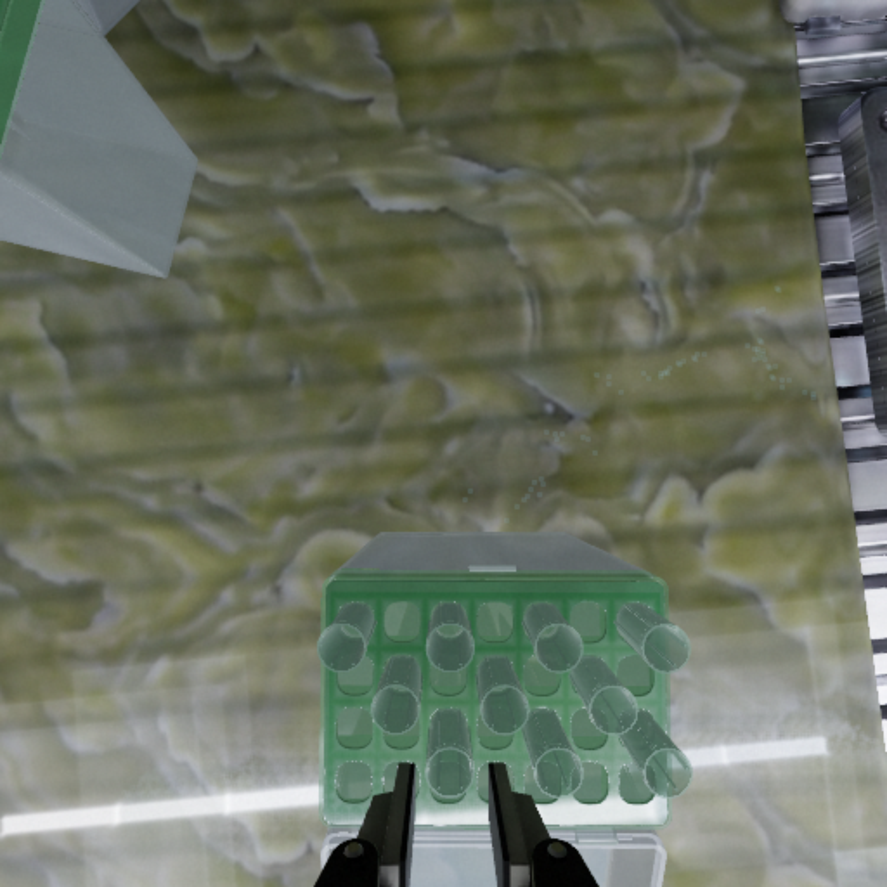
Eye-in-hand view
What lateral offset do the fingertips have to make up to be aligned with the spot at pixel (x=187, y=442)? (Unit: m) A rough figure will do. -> Left: 0.17 m.
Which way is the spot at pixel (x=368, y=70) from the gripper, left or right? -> Left.
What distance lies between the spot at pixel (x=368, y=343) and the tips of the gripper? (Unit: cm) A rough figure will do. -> 24 cm.
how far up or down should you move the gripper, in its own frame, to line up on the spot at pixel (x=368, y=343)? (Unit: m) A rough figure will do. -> Up: 0.18 m.
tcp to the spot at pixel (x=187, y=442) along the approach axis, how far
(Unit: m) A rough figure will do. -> 0.16 m.
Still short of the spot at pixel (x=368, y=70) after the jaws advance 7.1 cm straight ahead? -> Yes.
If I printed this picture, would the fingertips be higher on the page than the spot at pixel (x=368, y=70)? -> No.
